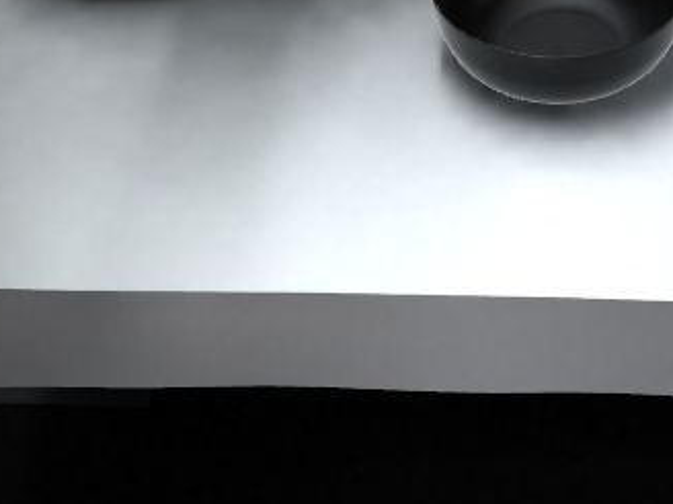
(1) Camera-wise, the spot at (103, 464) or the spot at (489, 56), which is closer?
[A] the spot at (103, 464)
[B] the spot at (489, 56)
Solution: B
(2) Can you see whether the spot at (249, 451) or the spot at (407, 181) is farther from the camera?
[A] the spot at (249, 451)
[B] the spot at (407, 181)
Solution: A
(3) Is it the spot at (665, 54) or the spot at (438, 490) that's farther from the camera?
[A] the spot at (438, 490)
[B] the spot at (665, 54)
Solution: A
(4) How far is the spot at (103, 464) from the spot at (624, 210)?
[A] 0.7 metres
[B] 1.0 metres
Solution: B
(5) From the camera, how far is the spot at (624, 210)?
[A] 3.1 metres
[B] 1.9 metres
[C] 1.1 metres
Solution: A
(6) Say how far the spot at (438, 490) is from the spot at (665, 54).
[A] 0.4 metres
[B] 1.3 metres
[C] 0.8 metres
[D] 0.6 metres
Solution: C
